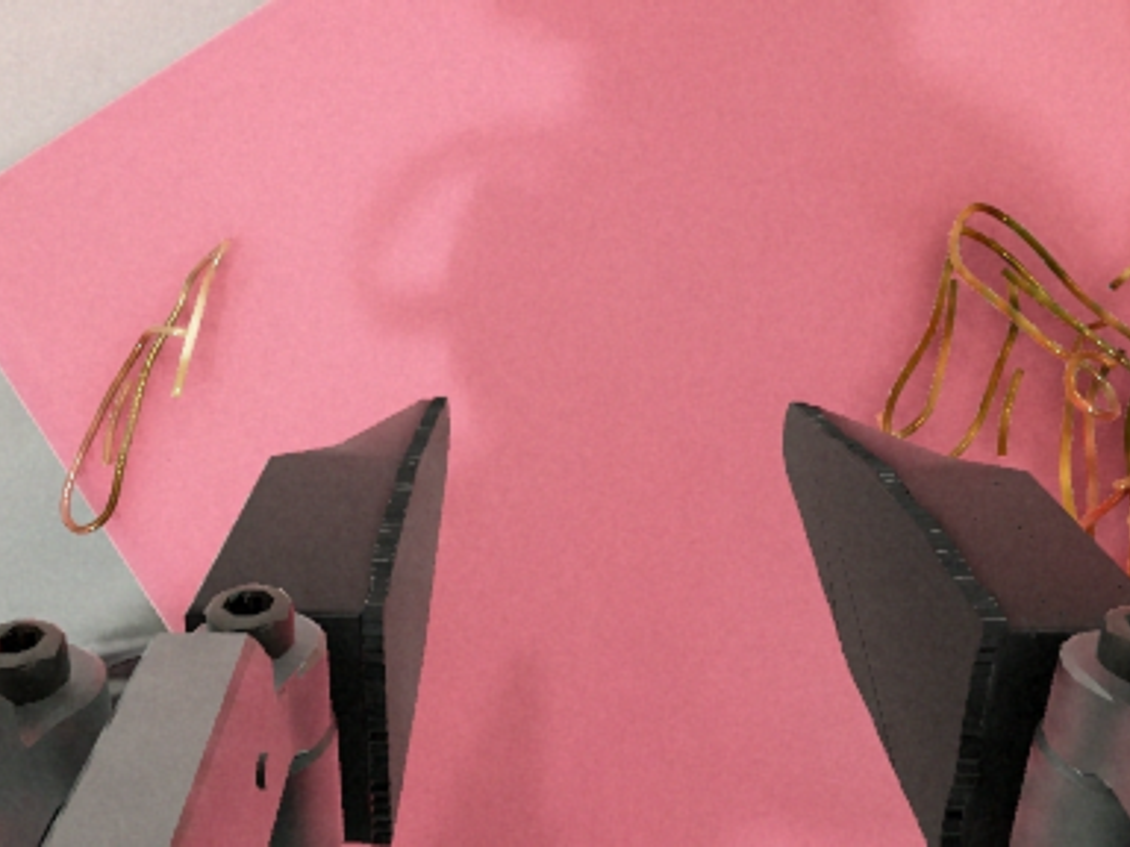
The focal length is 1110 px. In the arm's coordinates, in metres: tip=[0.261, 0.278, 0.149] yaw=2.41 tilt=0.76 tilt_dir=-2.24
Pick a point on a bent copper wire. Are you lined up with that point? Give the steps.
Bent copper wire: pixel (1110, 354)
Where the gripper would land, going straight down: (609, 586)
Offset right in the image ≈ 0.096 m
Offset up in the image ≈ 0.044 m
Image right, in the arm's axes = (cos(yaw), sin(yaw)) = (cos(2.41), sin(2.41)) = (-0.744, 0.668)
Image up, in the arm's axes = (-sin(yaw), cos(yaw)) = (-0.668, -0.744)
Move = offset right · image right + offset up · image up = 0.096 · (-0.744, 0.668) + 0.044 · (-0.668, -0.744) = (-0.101, 0.031) m
Target = tip + move = (0.261, 0.278) + (-0.101, 0.031) = (0.160, 0.309) m
Distance to move = √((-0.101)² + 0.031²) = 0.106 m
Lined up (within 0.02 m)? 0.106 ≥ 0.02, so no
